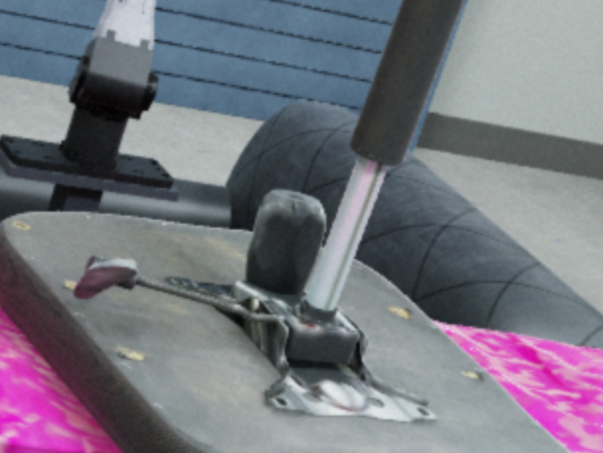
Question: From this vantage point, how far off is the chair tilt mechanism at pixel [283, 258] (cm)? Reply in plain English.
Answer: The estimated depth of the chair tilt mechanism at pixel [283, 258] from the camera is 189 cm.

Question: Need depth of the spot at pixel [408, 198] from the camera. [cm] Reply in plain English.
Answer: The z-distance from the camera to the spot at pixel [408, 198] is 280 cm.

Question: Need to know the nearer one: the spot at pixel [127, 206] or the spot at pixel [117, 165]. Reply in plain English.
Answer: Of the spot at pixel [117, 165] and the spot at pixel [127, 206], the one nearer the lens is the spot at pixel [117, 165].

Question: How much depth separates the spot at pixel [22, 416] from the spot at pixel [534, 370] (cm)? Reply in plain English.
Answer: Taking the spot at pixel [22, 416] as the reference, the spot at pixel [534, 370] is farther away by 53 cm.

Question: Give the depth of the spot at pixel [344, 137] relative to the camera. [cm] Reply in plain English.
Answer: The z-distance from the camera to the spot at pixel [344, 137] is 298 cm.

